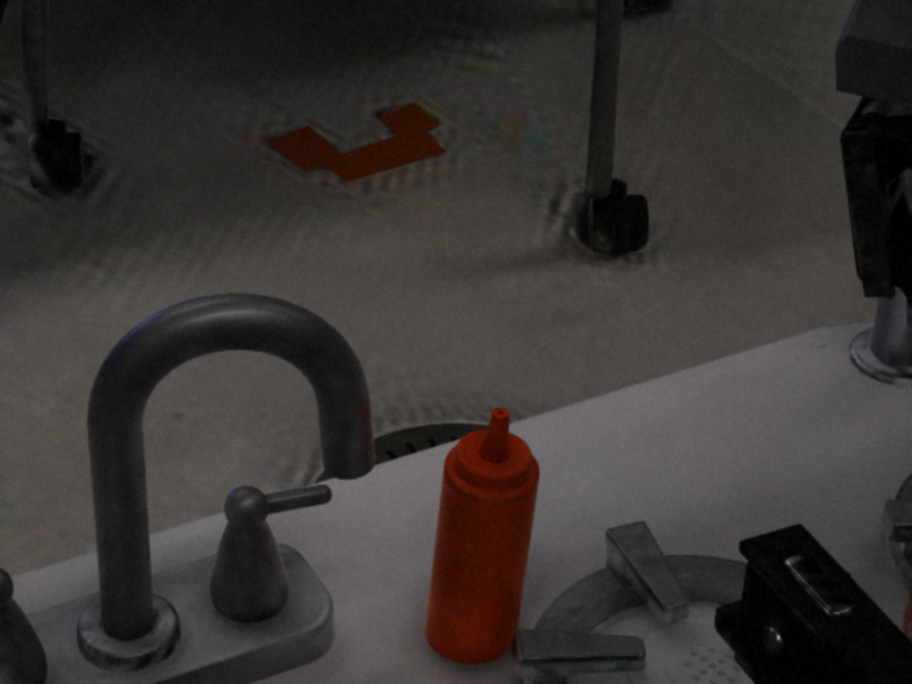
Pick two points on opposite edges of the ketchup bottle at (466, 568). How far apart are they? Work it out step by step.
Physical size ≈ 3.5 cm
Edge pixels: (433, 564), (525, 577)
Apparent size = √((525 - 433)² + (577 - 564)²) = 93 px
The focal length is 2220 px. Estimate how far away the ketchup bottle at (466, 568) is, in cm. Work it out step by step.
Depth = focal length × physical size / apparent size = 2220 × 3.5 / 93 = 83.5 cm
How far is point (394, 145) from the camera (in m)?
2.044
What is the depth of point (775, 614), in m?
0.437
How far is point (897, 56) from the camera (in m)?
0.576
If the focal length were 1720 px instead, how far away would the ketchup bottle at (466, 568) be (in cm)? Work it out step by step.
Depth = focal length × physical size / apparent size = 1720 × 3.5 / 93 = 64.7 cm
